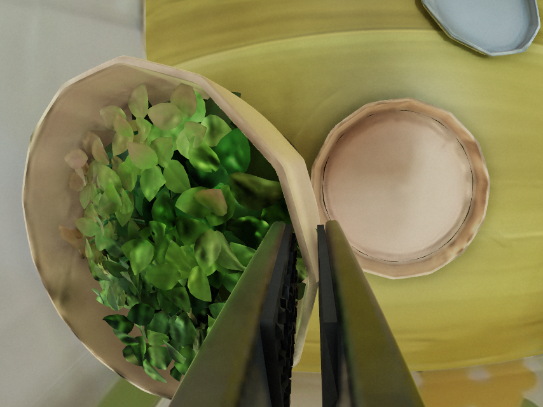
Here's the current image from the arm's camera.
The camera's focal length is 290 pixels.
Which is nearer in depth, the spot at column 195, row 281 or the pink saucer @ column 415, row 162? Answer in JSON.
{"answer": "spot at column 195, row 281"}
Order the spot at column 121, row 243 and the spot at column 149, row 65 by distance to the camera: which is closest? Answer in JSON.
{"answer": "spot at column 149, row 65"}
distance camera the spot at column 290, row 321
In centimetres, please. Answer in JSON.
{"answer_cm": 6.3}
